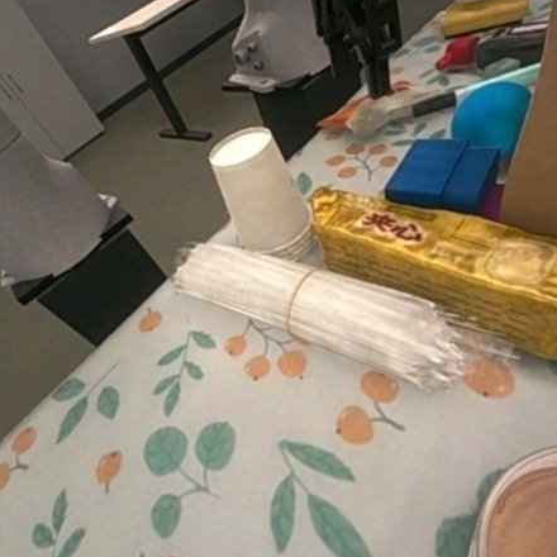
How far into the scene is the spot at (361,106), counting from the camera?
[a] 41.5 cm
[b] 82.4 cm
a
So how far away from us is the spot at (125,306) in this picture?
[a] 50.7 cm
[b] 391.5 cm
[c] 100.3 cm
[d] 198.1 cm
a
What is the depth value of the spot at (369,331)?
[a] 11.8 cm
[b] 21.4 cm
b
How far away does the spot at (56,219) sit from the point where this was shot?
[a] 41.4 cm
[b] 147.9 cm
[c] 96.7 cm
[d] 63.2 cm
a
Is distance camera to the spot at (503,309) smaller than 10 cm?
[a] Yes
[b] No
b
Using depth, how far is the spot at (369,331) from the spot at (56,219)?
[a] 17.9 cm
[b] 8.2 cm
[c] 85.0 cm
[d] 39.0 cm
d
How far is the spot at (505,220) to the spot at (537,229)?
[a] 3.4 cm
[b] 1.6 cm
[c] 14.5 cm
[d] 7.0 cm
b
